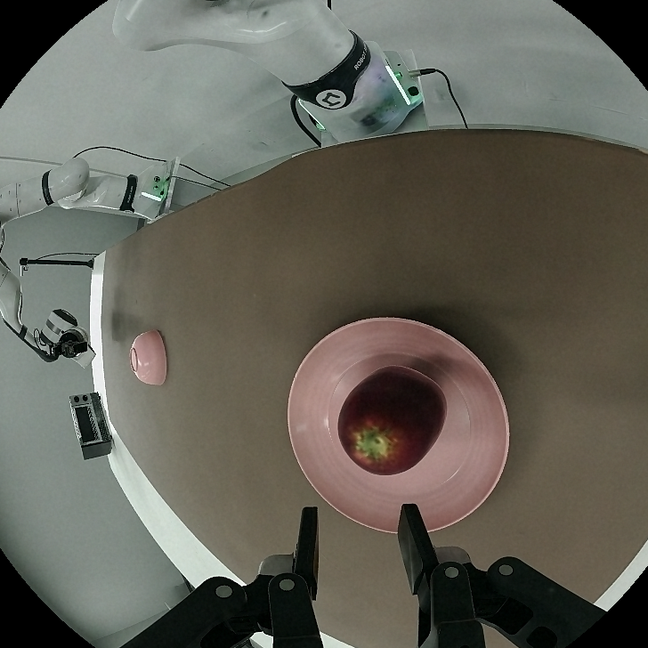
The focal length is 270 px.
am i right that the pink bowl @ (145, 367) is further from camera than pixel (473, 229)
yes

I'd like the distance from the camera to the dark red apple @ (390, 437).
approximately 140 mm

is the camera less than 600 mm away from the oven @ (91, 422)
no

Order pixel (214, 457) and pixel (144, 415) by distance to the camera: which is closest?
pixel (214, 457)

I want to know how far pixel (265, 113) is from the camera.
approximately 893 mm

